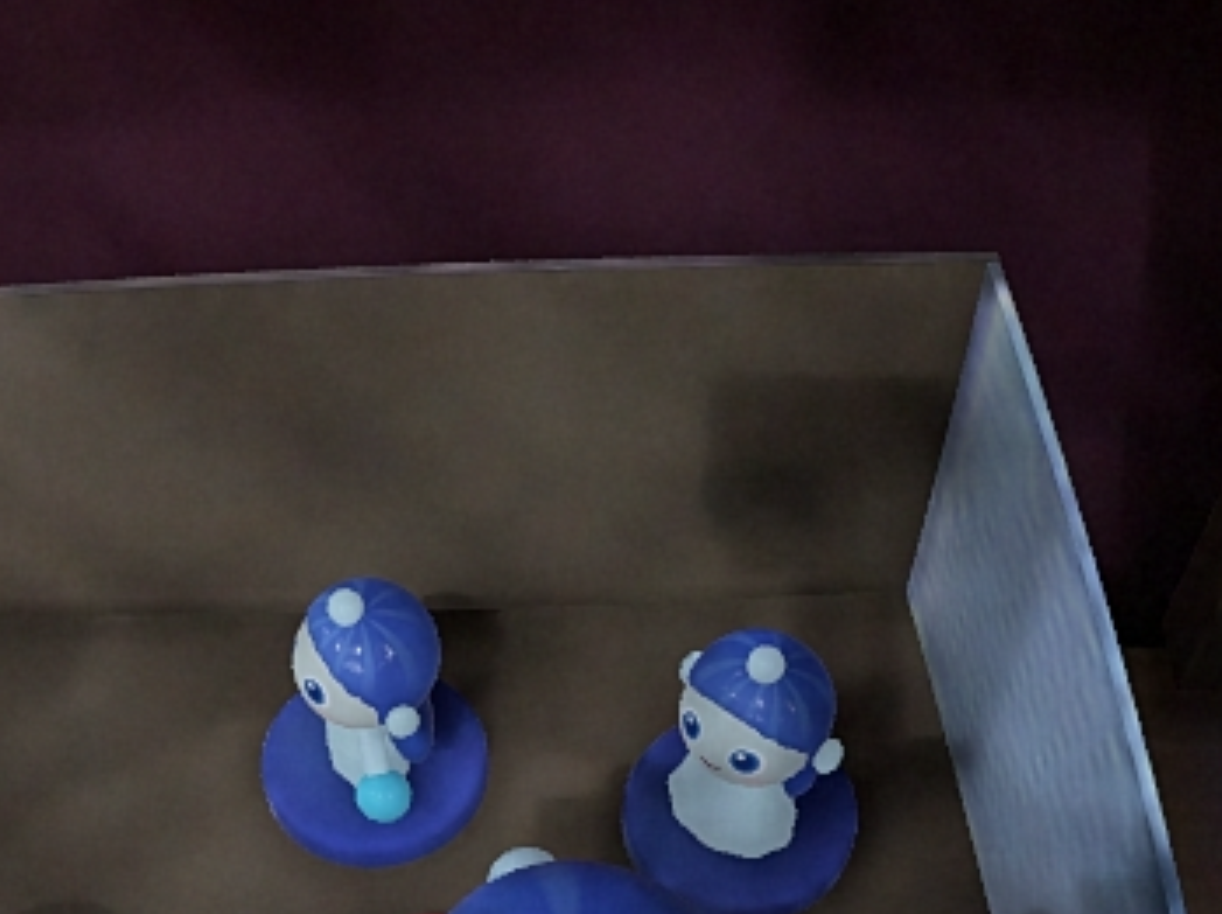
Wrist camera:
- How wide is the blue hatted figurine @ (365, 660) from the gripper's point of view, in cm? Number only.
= 4.2
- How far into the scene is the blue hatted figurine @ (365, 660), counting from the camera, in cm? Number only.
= 22.1
